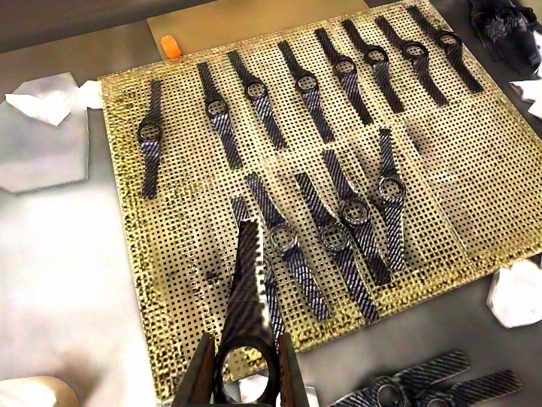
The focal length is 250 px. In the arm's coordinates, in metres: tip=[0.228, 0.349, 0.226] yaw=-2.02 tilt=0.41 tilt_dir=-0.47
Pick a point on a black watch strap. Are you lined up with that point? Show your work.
Black watch strap: pixel (274, 131)
Where the gripper would land: (253, 314)
Gap right in the picture ≈ 0.031 m
Gap up in the picture ≈ 0.254 m
Picture right, in the arm's axes = (cos(yaw), sin(yaw)) = (cos(-2.02), sin(-2.02)) = (-0.434, -0.901)
Picture up, in the arm's axes = (-sin(yaw), cos(yaw)) = (0.901, -0.434)
Move = gap right · picture right + gap up · picture up = 0.031 · (-0.434, -0.901) + 0.254 · (0.901, -0.434) = (0.215, -0.138) m
Goal = tip + move = (0.228, 0.349) + (0.215, -0.138) = (0.443, 0.211) m
Length of the move = √(0.215² + (-0.138)²) = 0.255 m
Lined up (within 0.02 m)? 0.255 ≥ 0.02, so no
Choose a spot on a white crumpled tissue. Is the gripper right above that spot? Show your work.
White crumpled tissue: pixel (531, 287)
Where the gripper would land: (253, 314)
Gap right in the picture ≈ 0.350 m
Gap up in the picture ≈ 0.030 m
Picture right, in the arm's axes = (cos(yaw), sin(yaw)) = (cos(-2.02), sin(-2.02)) = (-0.434, -0.901)
Picture up, in the arm's axes = (-sin(yaw), cos(yaw)) = (0.901, -0.434)
Move = gap right · picture right + gap up · picture up = 0.350 · (-0.434, -0.901) + 0.030 · (0.901, -0.434) = (-0.125, -0.328) m
Goal = tip + move = (0.228, 0.349) + (-0.125, -0.328) = (0.103, 0.021) m
Length of the move = √((-0.125)² + (-0.328)²) = 0.351 m
Lined up (within 0.02 m)? 0.351 ≥ 0.02, so no
